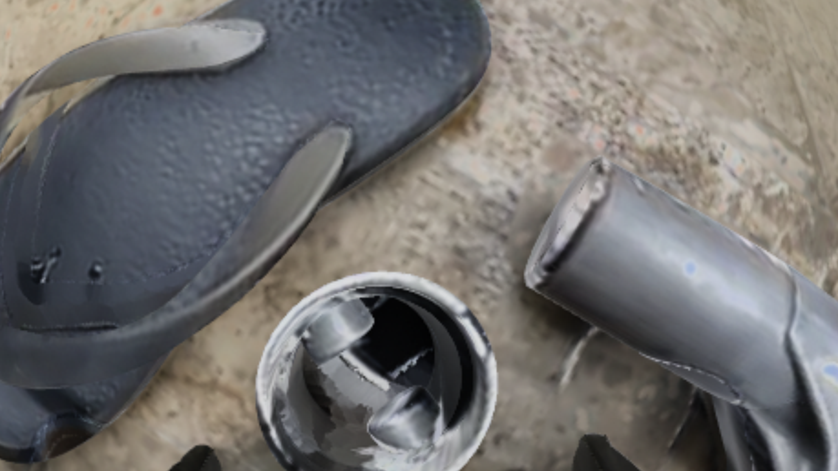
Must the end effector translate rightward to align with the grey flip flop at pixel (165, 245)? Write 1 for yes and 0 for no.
0

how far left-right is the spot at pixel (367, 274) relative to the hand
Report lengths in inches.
Maybe 0.2 in left.

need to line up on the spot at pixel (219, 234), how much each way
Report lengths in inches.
You'd go 2.2 in left and 0.3 in up.

